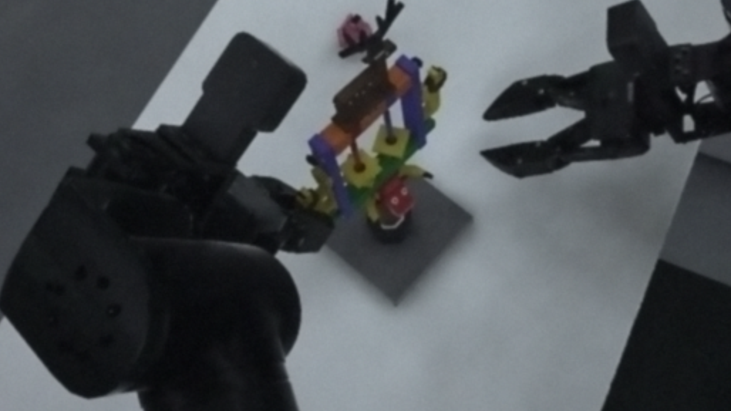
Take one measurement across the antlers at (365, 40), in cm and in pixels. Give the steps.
Real size ≈ 5.4 cm
Edge pixels: (345, 58), (399, 12)
Size in pixels = √((399 - 345)² + (58 - 12)²) = 71 px
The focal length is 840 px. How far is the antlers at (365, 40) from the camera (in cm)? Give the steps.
Distance = focal length · real size / size in pixels = 840 · 5.4 / 71 = 63.9 cm
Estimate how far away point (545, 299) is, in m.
0.869
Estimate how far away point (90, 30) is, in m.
1.990
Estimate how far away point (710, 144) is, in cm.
175.4
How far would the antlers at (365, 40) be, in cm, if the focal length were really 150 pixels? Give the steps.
Distance = focal length · real size / size in pixels = 150 · 5.4 / 71 = 11.4 cm
